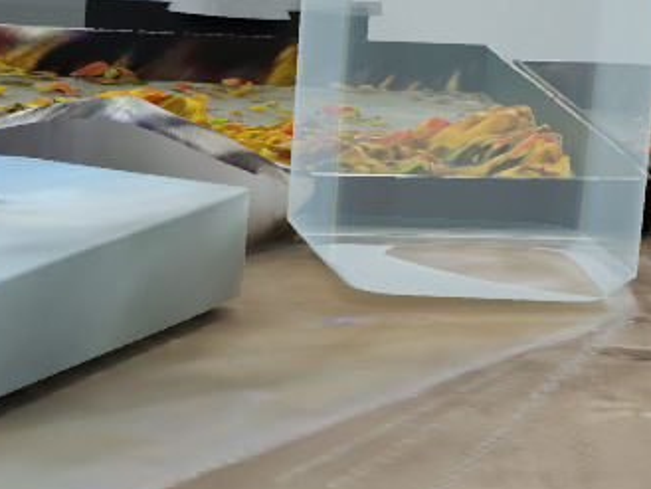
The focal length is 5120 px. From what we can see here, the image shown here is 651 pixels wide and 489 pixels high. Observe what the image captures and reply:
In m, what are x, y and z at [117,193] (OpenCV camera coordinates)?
(-0.091, -0.022, 2.231)

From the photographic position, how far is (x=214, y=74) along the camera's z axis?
289.0cm

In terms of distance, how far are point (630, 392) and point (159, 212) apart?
0.217 metres

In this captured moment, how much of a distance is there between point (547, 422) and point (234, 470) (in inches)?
6.18

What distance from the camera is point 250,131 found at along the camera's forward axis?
2.664 metres

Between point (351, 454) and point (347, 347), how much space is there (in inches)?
6.44

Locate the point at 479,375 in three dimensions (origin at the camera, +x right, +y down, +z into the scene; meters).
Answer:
(0.065, 0.055, 2.171)

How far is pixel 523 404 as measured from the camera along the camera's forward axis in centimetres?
213.0

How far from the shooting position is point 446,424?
209.5 cm

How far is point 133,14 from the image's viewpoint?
10.078ft

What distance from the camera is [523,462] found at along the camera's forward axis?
204.8 cm

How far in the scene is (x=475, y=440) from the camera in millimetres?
2074

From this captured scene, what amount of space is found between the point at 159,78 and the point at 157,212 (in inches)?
27.42

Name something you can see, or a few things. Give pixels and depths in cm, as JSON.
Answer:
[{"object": "clear plastic container", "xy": [507, 42], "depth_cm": 225.6}]

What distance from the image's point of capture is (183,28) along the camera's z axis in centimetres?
307.4
